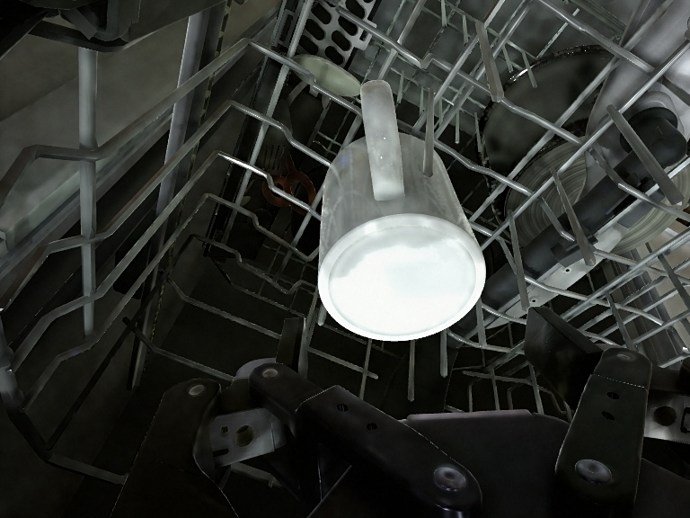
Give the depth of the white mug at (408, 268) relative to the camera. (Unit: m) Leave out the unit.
0.194
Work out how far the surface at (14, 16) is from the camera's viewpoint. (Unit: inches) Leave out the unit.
3.3
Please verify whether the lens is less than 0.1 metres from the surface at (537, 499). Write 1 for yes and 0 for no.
1
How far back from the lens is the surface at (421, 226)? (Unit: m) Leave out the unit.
0.178
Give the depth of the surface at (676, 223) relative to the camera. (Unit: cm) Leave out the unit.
77.5
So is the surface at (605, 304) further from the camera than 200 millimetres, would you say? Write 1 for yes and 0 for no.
1
